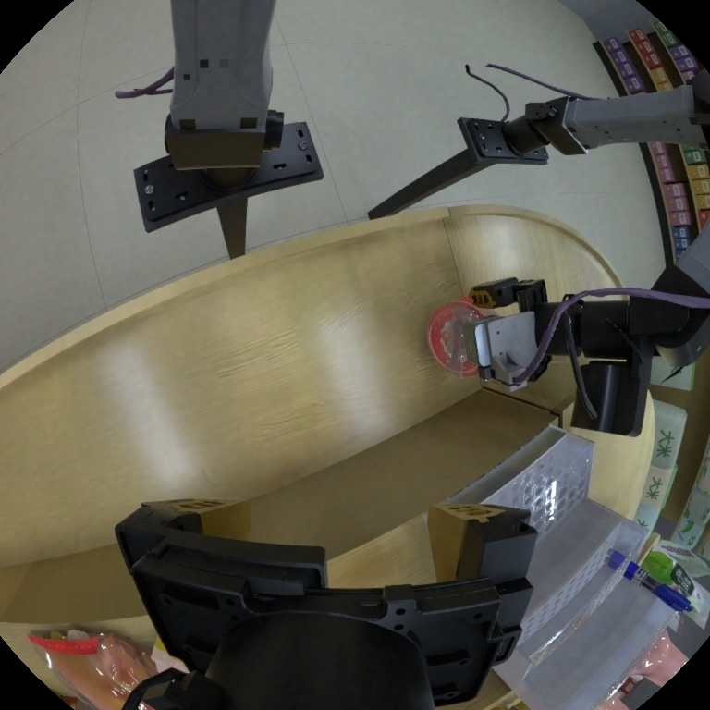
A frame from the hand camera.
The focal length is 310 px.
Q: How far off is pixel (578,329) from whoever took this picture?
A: 24.6 cm
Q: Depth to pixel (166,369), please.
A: 29.2 cm
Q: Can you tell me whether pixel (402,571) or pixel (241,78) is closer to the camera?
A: pixel (241,78)
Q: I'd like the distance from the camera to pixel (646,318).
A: 16.9 cm
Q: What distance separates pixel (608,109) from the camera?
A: 20.2 cm
